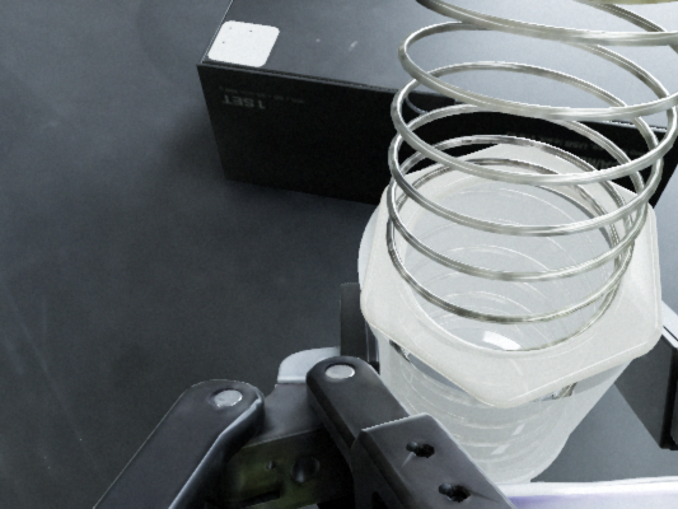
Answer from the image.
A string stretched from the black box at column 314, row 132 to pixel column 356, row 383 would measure 217 mm.
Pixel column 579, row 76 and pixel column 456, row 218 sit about 210 mm from each other.
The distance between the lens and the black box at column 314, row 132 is 319 mm.
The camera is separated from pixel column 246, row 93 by 308 mm.
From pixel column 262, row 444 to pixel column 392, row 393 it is 22 mm.
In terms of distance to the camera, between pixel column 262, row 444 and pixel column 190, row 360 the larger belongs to pixel column 190, row 360.
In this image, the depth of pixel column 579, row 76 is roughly 290 mm.
